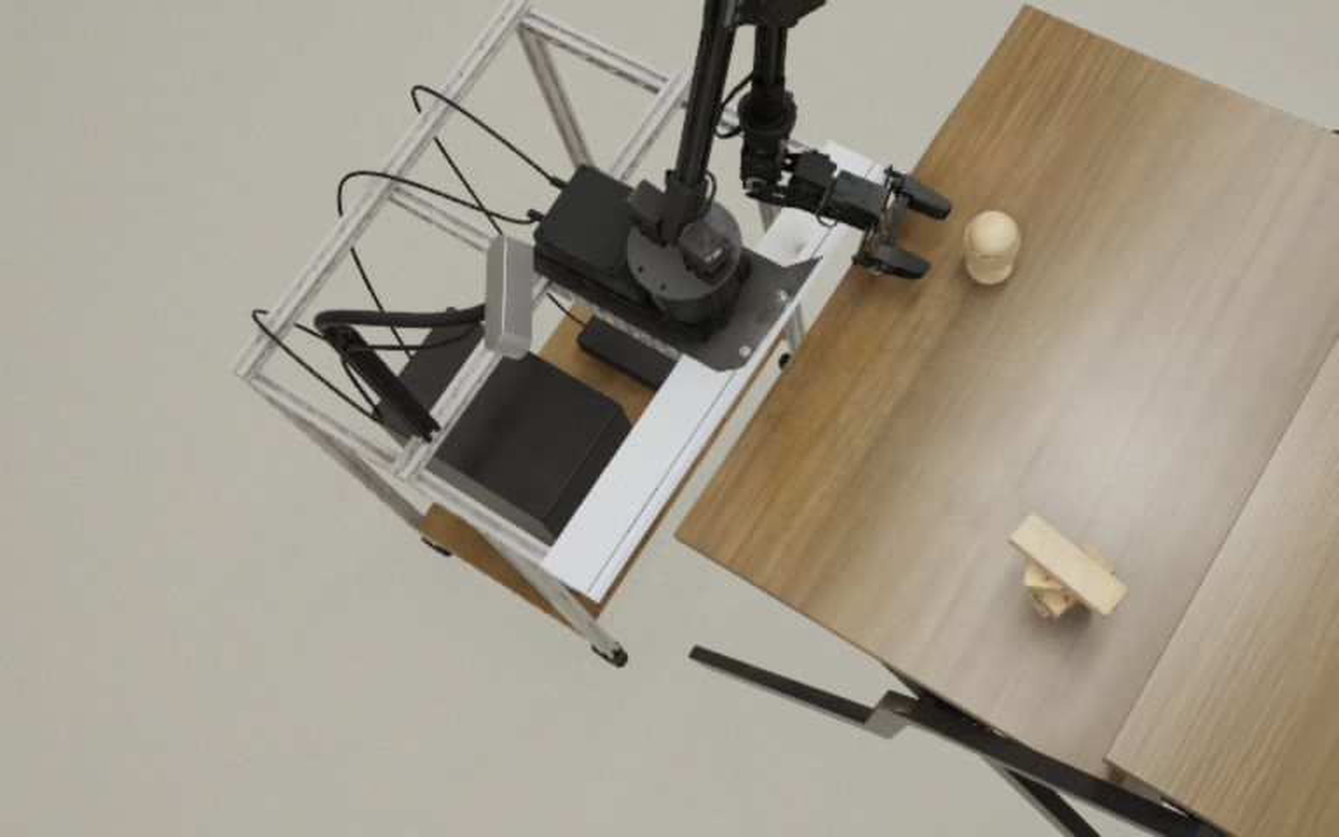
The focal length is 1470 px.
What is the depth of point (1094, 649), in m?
1.22
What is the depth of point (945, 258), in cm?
136.0
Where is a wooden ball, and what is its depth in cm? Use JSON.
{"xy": [994, 224], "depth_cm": 127.7}
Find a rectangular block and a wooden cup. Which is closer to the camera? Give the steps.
Rectangular block: pixel (1046, 541), depth ≈ 116.4 cm
Wooden cup: pixel (989, 276), depth ≈ 133.9 cm
Compare the depths: 116.4 < 133.9
Answer: rectangular block
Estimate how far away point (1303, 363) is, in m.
1.27
